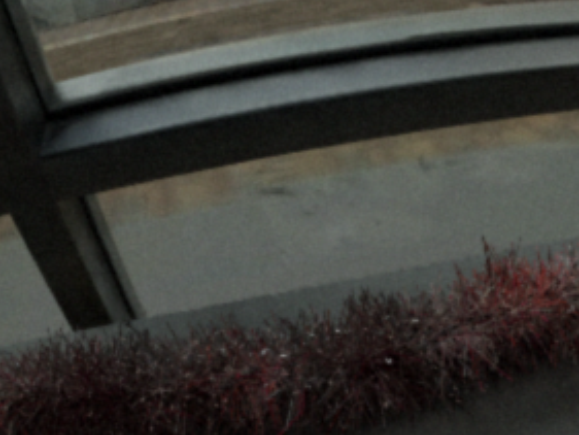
Judging by eye, the surface at <373, 287> is 43 centimeters from the camera.
Seen from the camera, the surface at <126, 170> lies at a depth of 50 centimeters.
The estimated distance from the surface at <36, 97> to the surface at <532, 75> is 38 centimeters.
In this image, the depth of the surface at <532, 75> is roughly 50 centimeters.
The range from the camera to the surface at <559, 398> is 36 centimeters.
The depth of the surface at <36, 97> is 50 centimeters.
As the crow flies, the surface at <373, 287> to the surface at <77, 258> is 26 centimeters.
The 3D distance between the surface at <126, 170> and the surface at <559, 398> comes to 34 centimeters.
